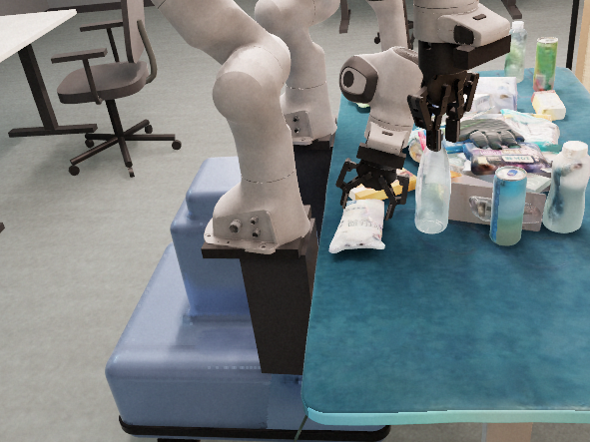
straight-line distance the spot at pixel (332, 177) to the white bottle seen at (570, 187) (m):
0.55
farther from viewpoint the green can seen at (542, 58) vs the clear bottle seen at (439, 187):
green can
the white tissue pack seen at (358, 234) observed depth (m):
1.23
viewer distance to the blue can seen at (508, 231) (m):
1.19
